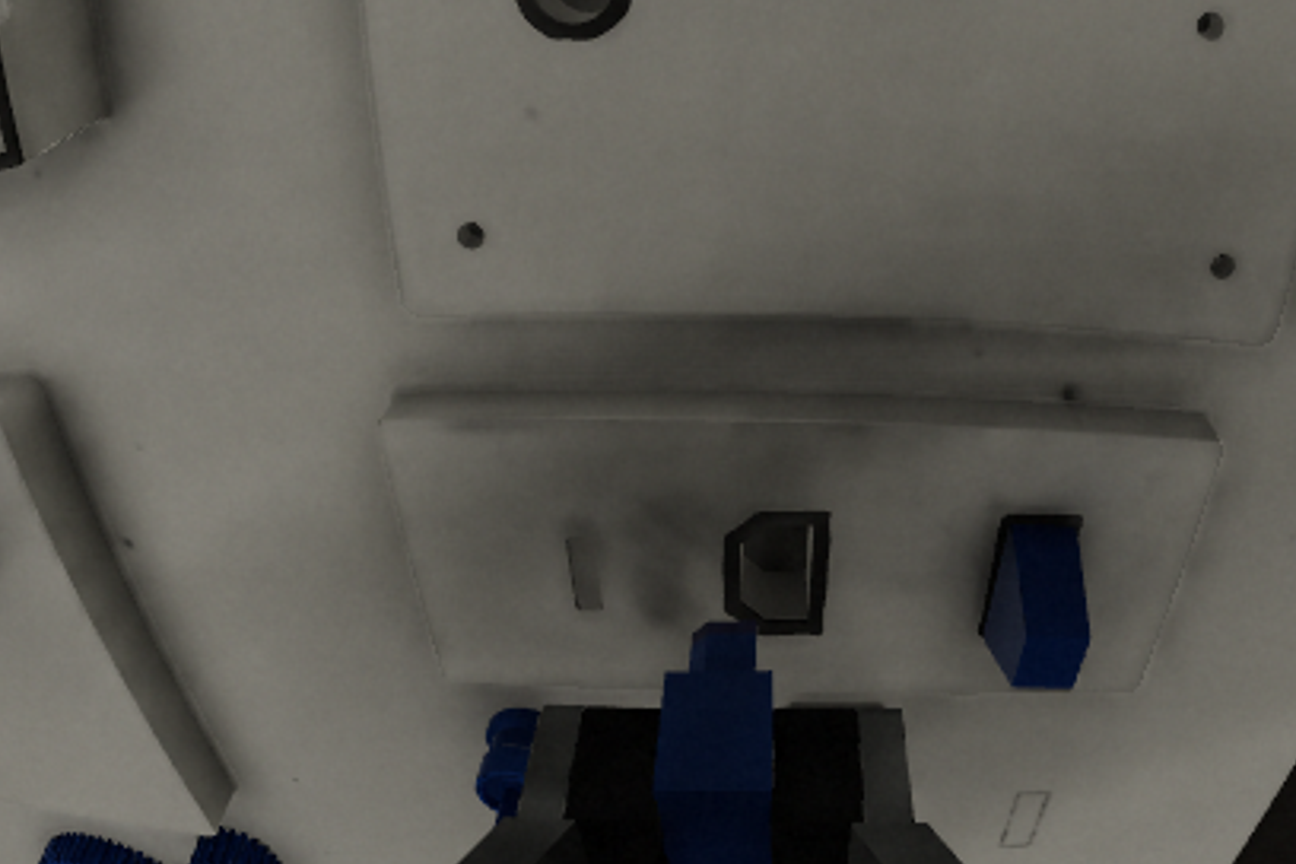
depth to the blue tapered block at column 1049, row 636:
12.3 cm
the blue tapered block at column 1049, row 636 longest dimension:
2.3 cm
